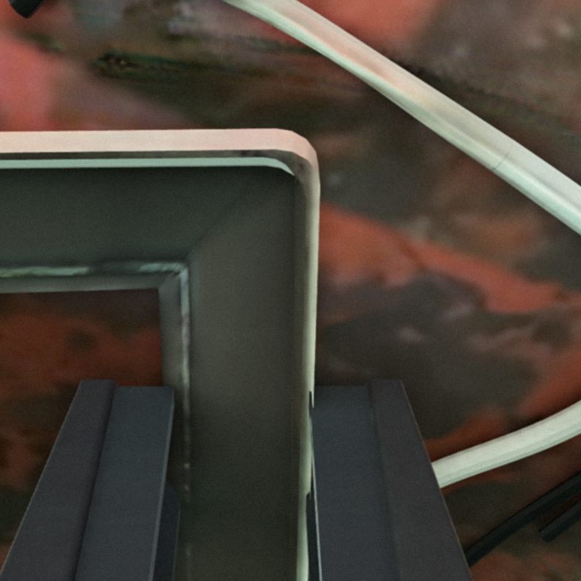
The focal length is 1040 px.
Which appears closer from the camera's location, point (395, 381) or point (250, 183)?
point (250, 183)

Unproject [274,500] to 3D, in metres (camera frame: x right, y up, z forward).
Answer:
(-0.002, -0.030, 0.148)

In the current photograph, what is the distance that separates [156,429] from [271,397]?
0.016 metres

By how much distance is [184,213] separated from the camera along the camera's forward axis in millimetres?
116

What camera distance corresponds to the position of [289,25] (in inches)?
4.59

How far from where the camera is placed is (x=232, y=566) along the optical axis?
16.0cm

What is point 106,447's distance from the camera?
124 mm

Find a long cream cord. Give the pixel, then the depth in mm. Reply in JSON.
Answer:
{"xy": [317, 33], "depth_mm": 116}

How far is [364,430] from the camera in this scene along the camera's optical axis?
127mm

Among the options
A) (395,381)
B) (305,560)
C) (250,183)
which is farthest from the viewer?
(305,560)

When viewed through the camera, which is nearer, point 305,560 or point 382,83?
point 382,83

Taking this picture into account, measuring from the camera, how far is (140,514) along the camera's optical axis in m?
0.113

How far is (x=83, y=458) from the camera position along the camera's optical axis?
120 millimetres

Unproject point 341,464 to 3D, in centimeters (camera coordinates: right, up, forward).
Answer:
(0.6, -2.0, 12.2)

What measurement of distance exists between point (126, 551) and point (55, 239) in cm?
3.6

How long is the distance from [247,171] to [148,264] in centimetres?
1.8

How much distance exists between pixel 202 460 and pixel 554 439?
59mm

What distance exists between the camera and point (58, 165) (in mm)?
108
